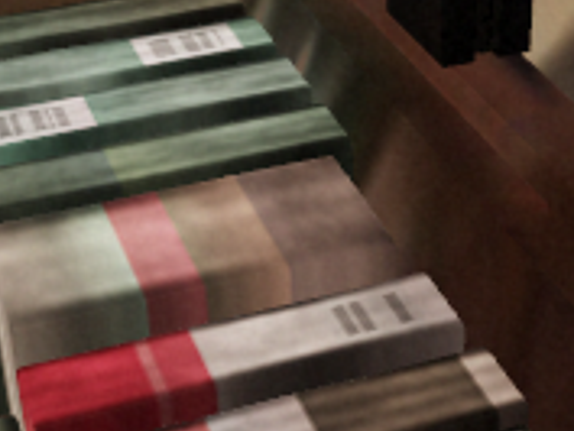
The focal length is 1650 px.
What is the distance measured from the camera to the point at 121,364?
12.06 inches

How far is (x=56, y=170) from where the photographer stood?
36.7cm

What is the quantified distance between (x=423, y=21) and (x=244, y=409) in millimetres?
80

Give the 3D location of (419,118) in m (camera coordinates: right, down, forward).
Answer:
(0.028, -0.021, 0.351)

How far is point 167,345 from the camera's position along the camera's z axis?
0.311m

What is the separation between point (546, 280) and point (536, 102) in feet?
0.171

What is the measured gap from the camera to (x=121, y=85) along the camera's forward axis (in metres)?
0.406

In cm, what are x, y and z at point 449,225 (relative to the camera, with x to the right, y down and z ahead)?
(3.4, 0.2, 34.0)

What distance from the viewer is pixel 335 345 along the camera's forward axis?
0.308 meters

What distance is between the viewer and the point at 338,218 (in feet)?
1.144

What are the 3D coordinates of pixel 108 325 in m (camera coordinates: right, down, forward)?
(-0.035, 0.022, 0.327)

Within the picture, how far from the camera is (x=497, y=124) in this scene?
33.5 centimetres

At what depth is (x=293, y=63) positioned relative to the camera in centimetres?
41.9

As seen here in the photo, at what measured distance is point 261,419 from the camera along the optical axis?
291 mm
